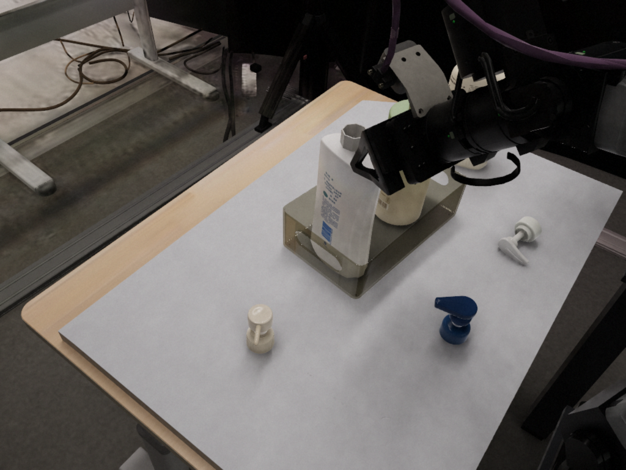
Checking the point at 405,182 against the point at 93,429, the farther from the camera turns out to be the point at 93,429.
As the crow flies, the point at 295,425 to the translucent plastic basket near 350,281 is 7.8 in.
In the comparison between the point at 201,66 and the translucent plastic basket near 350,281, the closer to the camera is the translucent plastic basket near 350,281.
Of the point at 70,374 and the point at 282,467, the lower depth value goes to the point at 282,467.
